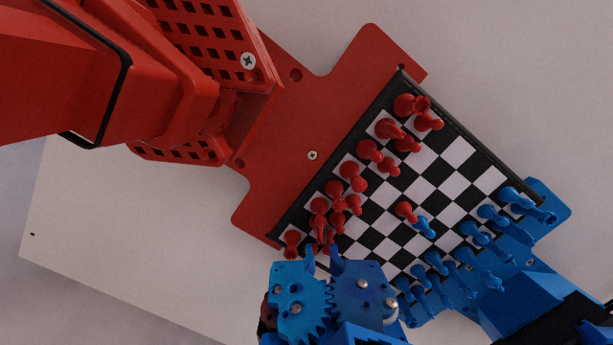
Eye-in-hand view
**Left or right: where is the red knight at (x=384, y=126) relative to the jaws?
A. left
B. right**
B.

**What distance along the pointing axis separates the jaws from the blue pawn at (x=423, y=220)?
A. 5.4cm
B. 2.8cm**
B.

**The gripper should point straight at the blue pawn at (x=423, y=220). How far must it move in each in-plane direction?
A. left: 10.5cm; up: 0.6cm
B. right: 10.5cm; up: 0.6cm**
B.

**if the hand moves 7cm straight ahead, does it still fall short of the surface at (x=566, y=168)
A. Yes
B. No**
B.

